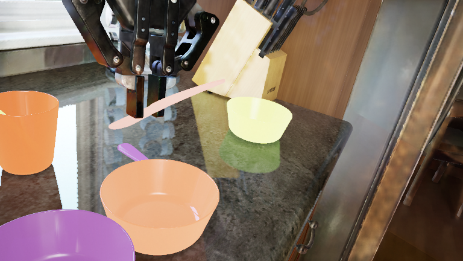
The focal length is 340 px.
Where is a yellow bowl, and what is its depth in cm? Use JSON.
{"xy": [274, 115], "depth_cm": 65.9}
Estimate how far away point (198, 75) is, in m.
0.795
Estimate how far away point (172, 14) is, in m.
0.282
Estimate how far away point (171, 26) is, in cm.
28.4
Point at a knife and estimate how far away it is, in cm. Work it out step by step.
Pixel: (285, 21)
Endpoints: (261, 57), (294, 6)
Size in the image = √((294 - 261)² + (57 - 6)²) = 61 px
Real size ≈ 11.8 cm
Depth = focal length × real size / size in the image = 340 × 11.8 / 61 = 65.8 cm
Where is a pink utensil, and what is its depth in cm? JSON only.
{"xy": [163, 103], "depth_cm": 27.2}
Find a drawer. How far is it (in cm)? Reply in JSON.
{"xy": [300, 248], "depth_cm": 56.2}
